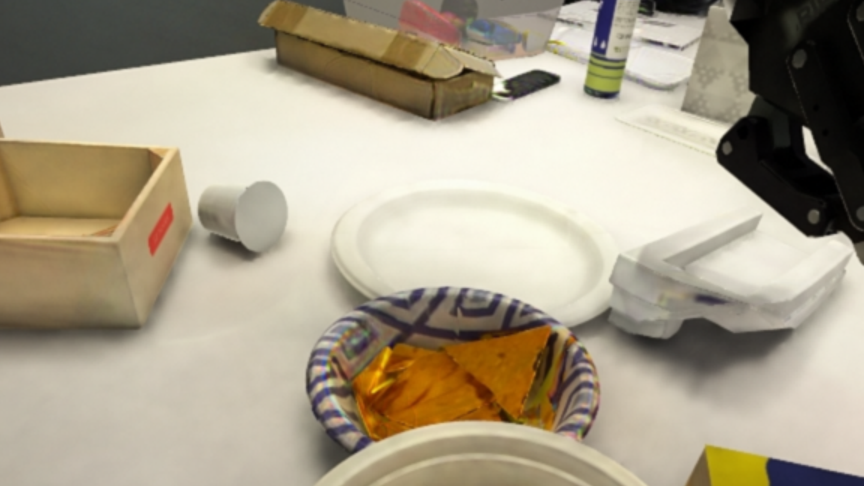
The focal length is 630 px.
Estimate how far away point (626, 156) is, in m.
0.707
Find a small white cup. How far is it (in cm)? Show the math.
Pixel: (227, 206)
Opposite edges: (243, 183), (243, 245)
Size in the image = 245 - 183 = 62 px
True size ≈ 4.4 cm
Distance from the camera = focal length × true size / size in the image = 630 × 4.4 / 62 = 44.7 cm
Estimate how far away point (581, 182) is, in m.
0.634
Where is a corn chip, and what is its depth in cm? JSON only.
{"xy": [518, 353], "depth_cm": 35.3}
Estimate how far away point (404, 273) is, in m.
0.457
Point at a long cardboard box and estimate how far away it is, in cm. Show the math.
Pixel: (447, 87)
Opposite edges: (258, 22), (491, 99)
Size in the image = √((491 - 258)² + (99 - 22)²) = 245 px
True size ≈ 29.9 cm
Distance from the camera = focal length × true size / size in the image = 630 × 29.9 / 245 = 76.9 cm
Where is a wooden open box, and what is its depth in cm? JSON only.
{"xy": [89, 273], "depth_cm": 35.1}
